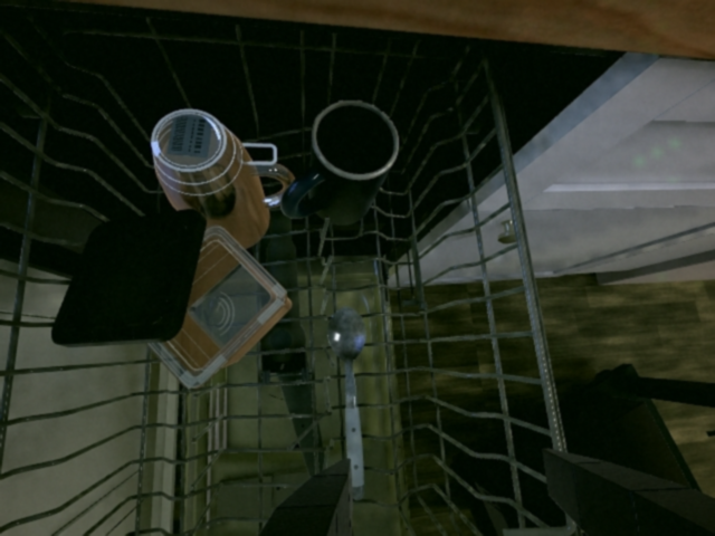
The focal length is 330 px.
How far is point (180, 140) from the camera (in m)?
0.228
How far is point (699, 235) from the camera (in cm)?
65.0
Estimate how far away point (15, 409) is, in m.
0.403
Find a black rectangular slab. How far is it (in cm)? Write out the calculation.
Position in the image: (115, 270)
Edge pixels: (113, 344), (143, 215)
Span in the image = √((143 - 113)² + (344 - 215)²) = 132 px
True span ≈ 9.9 cm
Depth = focal length · true span / span in the image = 330 · 9.9 / 132 = 24.8 cm
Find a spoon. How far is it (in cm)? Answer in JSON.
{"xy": [346, 345], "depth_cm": 36.4}
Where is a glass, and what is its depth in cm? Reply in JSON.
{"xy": [218, 181], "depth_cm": 24.0}
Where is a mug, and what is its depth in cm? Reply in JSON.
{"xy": [365, 156], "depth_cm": 27.2}
